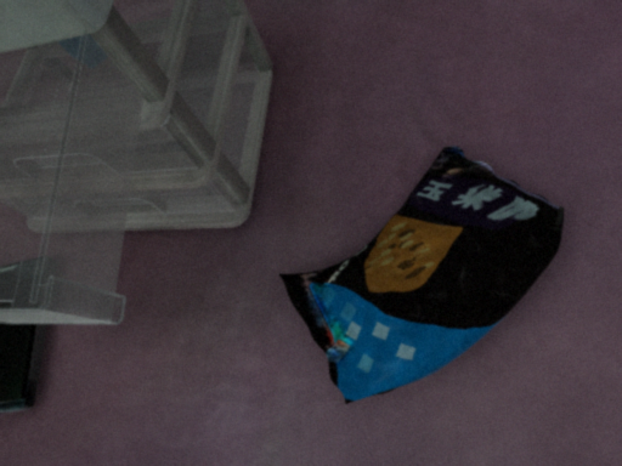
In this picture, how far from the camera is the spot at (570, 336) (mm)? -> 289 mm.
How much is the distance from the spot at (570, 336) to the spot at (597, 186) (mm)? -> 104 mm.
What's the camera depth reading for the spot at (316, 444) (mm)? -> 301 mm.
I want to know how far the spot at (27, 348) is from the camera. (Unit: mm) -> 372 mm.
Looking at this photo, would you say the spot at (597, 186) is nearer to the camera than the spot at (405, 316)? True or false? -> False.
Does the spot at (278, 113) lie beyond 1000 mm of the camera? True or false? -> False.
From this vantage point, how far off is the spot at (185, 4) (mm)? -> 306 mm.
